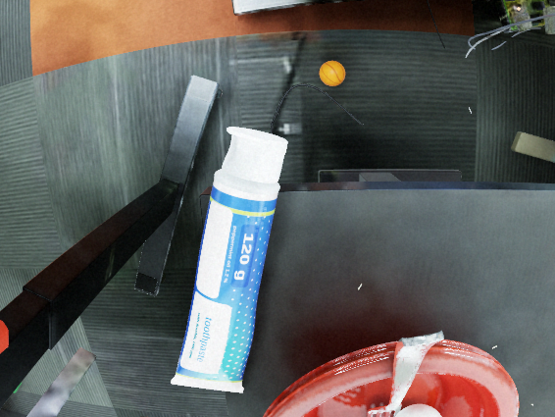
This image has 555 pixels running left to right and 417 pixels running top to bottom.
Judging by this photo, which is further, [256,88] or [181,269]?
[181,269]

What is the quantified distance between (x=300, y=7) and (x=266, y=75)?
19.3 cm

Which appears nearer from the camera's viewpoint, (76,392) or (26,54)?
(26,54)

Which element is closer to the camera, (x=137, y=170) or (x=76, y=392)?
(x=137, y=170)

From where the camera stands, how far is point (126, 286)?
3.499 feet

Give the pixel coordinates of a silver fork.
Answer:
(410, 363)

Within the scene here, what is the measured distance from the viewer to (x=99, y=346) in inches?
45.03

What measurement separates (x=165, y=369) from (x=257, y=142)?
119.5 centimetres

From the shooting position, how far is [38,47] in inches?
34.40

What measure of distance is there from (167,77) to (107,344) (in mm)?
889

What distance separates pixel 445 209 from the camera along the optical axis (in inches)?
8.22

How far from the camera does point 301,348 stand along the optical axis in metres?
0.239

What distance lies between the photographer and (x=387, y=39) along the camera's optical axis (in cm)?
84.3

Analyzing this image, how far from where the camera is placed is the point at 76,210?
100.6 cm

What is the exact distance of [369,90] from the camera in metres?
0.882

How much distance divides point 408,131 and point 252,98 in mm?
399

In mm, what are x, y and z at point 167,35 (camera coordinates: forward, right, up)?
(864, -277, 443)

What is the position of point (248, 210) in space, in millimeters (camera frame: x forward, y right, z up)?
(177, -14, -1)
